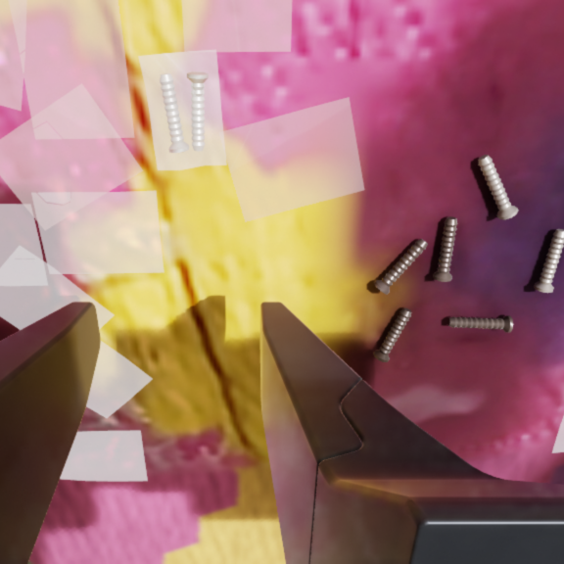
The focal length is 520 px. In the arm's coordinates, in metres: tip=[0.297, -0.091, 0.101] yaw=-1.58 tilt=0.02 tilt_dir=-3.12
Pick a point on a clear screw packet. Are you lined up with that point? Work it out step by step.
Clear screw packet: pixel (174, 92)
Where the gripper would land: (191, 268)
Error right in the picture ≈ 0.000 m
Error up in the picture ≈ 0.041 m
Picture right, in the arm's axes = (cos(yaw), sin(yaw)) = (cos(-1.58), sin(-1.58)) = (-0.009, -1.000)
Picture up, in the arm's axes = (-sin(yaw), cos(yaw)) = (1.000, -0.009)
Move = error right × picture right + error up × picture up = 0.000 × (-0.009, -1.000) + 0.041 × (1.000, -0.009) = (0.041, 0.000) m
Goal = tip + move = (0.297, -0.091) + (0.041, 0.000) = (0.338, -0.091) m
Distance to move = √(0.041² + 0.000²) = 0.041 m
Lined up (within 0.02 m)? 0.041 ≥ 0.02, so no
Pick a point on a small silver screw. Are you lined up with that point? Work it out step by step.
Small silver screw: pixel (547, 286)
Where the gripper would land: (191, 268)
Error right in the picture ≈ 0.086 m
Error up in the picture ≈ -0.003 m
Picture right, in the arm's axes = (cos(yaw), sin(yaw)) = (cos(-1.58), sin(-1.58)) = (-0.009, -1.000)
Picture up, in the arm's axes = (-sin(yaw), cos(yaw)) = (1.000, -0.009)
Move = error right × picture right + error up × picture up = 0.086 × (-0.009, -1.000) + (-0.003) × (1.000, -0.009) = (-0.004, -0.086) m
Goal = tip + move = (0.297, -0.091) + (-0.004, -0.086) = (0.293, -0.177) m
Distance to move = √((-0.004)² + (-0.086)²) = 0.086 m
Lined up (within 0.02 m)? 0.086 ≥ 0.02, so no
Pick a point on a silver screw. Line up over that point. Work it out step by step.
Silver screw: pixel (453, 321)
Where the gripper would land: (191, 268)
Error right in the picture ≈ 0.066 m
Error up in the picture ≈ -0.013 m
Picture right, in the arm's axes = (cos(yaw), sin(yaw)) = (cos(-1.58), sin(-1.58)) = (-0.009, -1.000)
Picture up, in the arm's axes = (-sin(yaw), cos(yaw)) = (1.000, -0.009)
Move = error right × picture right + error up × picture up = 0.066 × (-0.009, -1.000) + (-0.013) × (1.000, -0.009) = (-0.014, -0.066) m
Goal = tip + move = (0.297, -0.091) + (-0.014, -0.066) = (0.283, -0.157) m
Distance to move = √((-0.014)² + (-0.066)²) = 0.067 m
Lined up before moving (within 0.02 m)? 0.067 ≥ 0.02, so no
